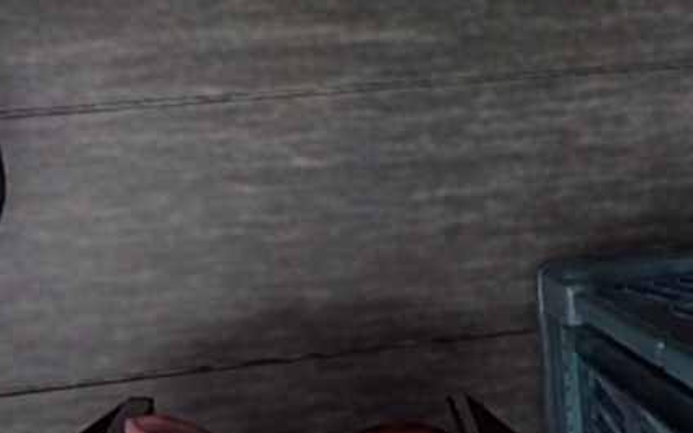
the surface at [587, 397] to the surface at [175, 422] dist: 12.0 cm.
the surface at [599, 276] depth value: 18.4 cm.
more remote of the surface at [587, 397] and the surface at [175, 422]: The surface at [587, 397].
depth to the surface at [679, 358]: 13.1 cm.
